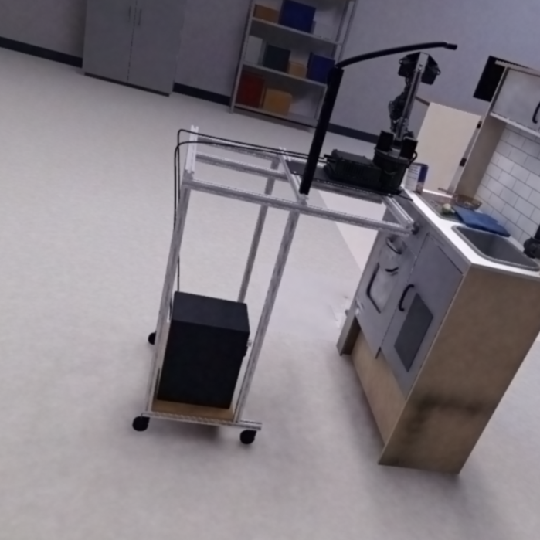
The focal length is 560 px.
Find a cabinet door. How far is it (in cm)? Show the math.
Pixel: (401, 339)
Edge pixels: (394, 377), (445, 254)
Span in the image = sqrt((445 - 394)^2 + (377 - 254)^2) = 133 px
Real span ≈ 39.4 cm
Depth = focal length * real span / span in the image = 560 * 39.4 / 133 = 165.9 cm
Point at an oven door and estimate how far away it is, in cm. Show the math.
Pixel: (385, 280)
Edge pixels: (370, 319), (400, 237)
Span in the image = sqrt((400 - 370)^2 + (319 - 237)^2) = 87 px
Real span ≈ 29.8 cm
Depth = focal length * real span / span in the image = 560 * 29.8 / 87 = 191.8 cm
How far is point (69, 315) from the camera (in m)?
1.919
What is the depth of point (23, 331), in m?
1.773
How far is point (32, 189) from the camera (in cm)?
278.4
